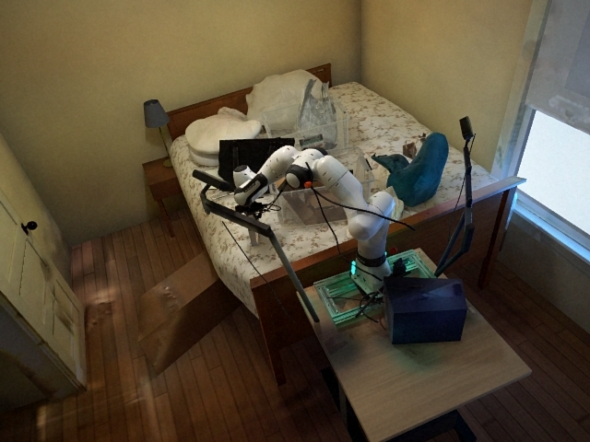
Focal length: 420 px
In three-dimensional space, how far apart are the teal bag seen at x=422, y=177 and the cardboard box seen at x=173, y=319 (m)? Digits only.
1.60
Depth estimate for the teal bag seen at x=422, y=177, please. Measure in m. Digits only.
2.18
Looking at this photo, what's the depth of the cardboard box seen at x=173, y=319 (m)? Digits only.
2.40
